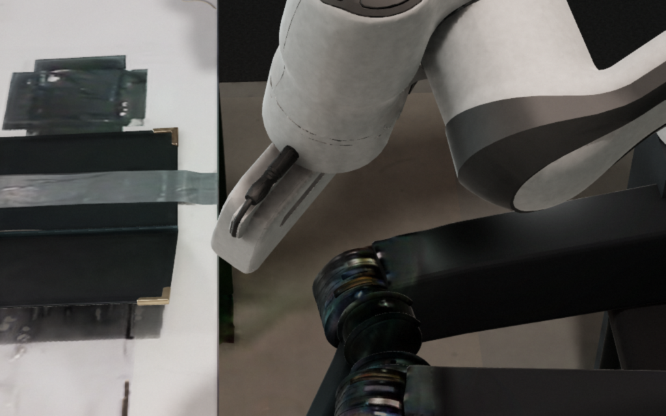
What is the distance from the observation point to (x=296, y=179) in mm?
875

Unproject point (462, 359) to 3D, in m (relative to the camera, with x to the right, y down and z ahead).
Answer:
(0.210, 0.246, 2.183)

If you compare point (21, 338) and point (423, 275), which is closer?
point (21, 338)

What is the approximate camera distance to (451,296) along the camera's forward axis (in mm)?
1584

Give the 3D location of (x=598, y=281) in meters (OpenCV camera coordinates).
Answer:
(0.317, 0.087, 1.605)

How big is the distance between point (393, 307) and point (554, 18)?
78.8 cm

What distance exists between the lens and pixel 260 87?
2728mm

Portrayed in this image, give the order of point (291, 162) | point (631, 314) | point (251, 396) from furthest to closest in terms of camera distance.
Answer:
point (251, 396)
point (631, 314)
point (291, 162)

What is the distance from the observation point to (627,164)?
2540 millimetres

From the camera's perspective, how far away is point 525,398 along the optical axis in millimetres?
1405

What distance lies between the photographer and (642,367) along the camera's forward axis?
1.578m

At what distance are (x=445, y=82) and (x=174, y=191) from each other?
0.619 metres

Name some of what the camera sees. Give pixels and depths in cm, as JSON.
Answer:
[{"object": "black rectangular cover", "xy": [119, 146], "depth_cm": 142.2}]

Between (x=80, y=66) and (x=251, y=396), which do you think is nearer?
(x=80, y=66)

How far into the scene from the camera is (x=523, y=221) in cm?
159.9

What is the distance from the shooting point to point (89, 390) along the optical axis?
118.0 centimetres

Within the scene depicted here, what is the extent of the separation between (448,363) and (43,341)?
1063 mm

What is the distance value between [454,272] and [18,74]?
0.548 m
